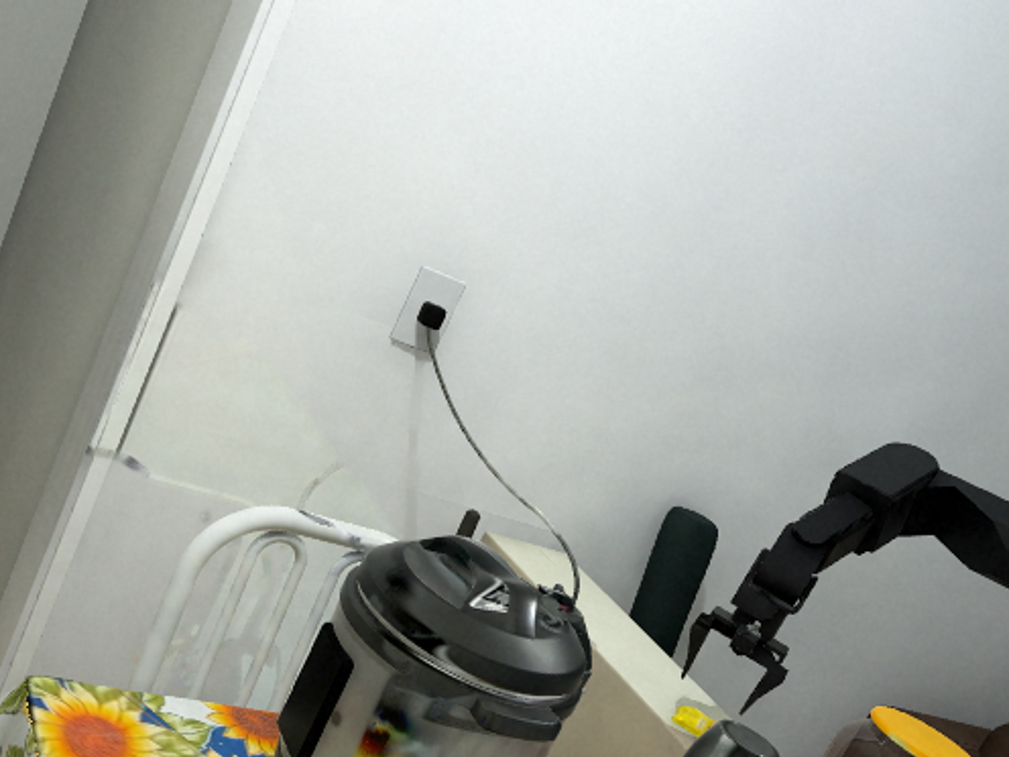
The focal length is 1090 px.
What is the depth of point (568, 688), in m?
1.12
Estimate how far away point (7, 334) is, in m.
2.48
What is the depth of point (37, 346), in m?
2.13
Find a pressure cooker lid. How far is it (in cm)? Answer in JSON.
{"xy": [485, 613], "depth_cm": 109.6}
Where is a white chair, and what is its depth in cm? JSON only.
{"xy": [298, 521], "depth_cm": 140.0}
